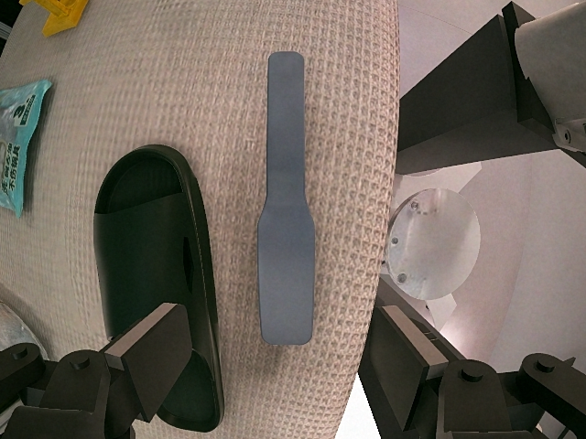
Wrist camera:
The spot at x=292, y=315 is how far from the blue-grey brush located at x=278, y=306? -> 1.2 centimetres
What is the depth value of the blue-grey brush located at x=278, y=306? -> 17.2 centimetres
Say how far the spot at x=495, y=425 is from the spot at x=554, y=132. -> 31.7 centimetres
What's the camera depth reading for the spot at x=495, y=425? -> 2.2 centimetres
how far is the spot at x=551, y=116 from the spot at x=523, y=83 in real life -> 4.8 centimetres
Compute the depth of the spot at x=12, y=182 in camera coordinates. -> 17.2 centimetres
